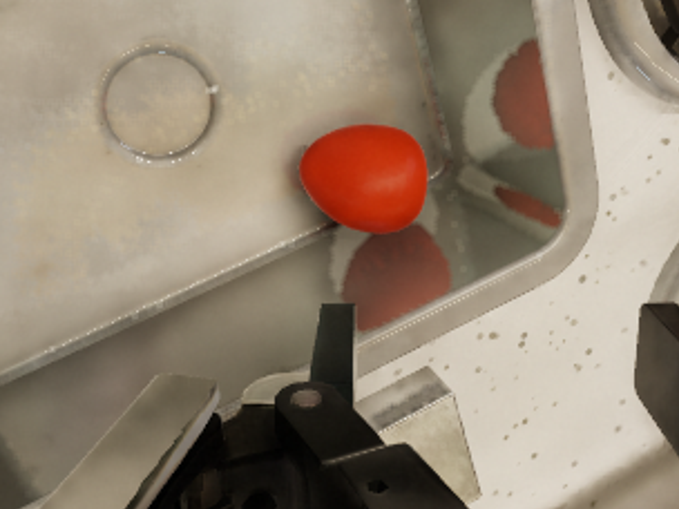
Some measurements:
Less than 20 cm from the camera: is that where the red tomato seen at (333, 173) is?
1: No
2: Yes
1: No
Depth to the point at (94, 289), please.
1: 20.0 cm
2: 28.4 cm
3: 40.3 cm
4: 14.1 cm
2: 28.4 cm
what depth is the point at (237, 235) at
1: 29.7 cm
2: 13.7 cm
1: 29.7 cm
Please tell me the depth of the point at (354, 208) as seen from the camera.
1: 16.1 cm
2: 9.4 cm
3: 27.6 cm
3: 27.6 cm
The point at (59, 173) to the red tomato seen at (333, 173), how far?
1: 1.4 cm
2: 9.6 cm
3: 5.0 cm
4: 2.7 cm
2: 9.6 cm
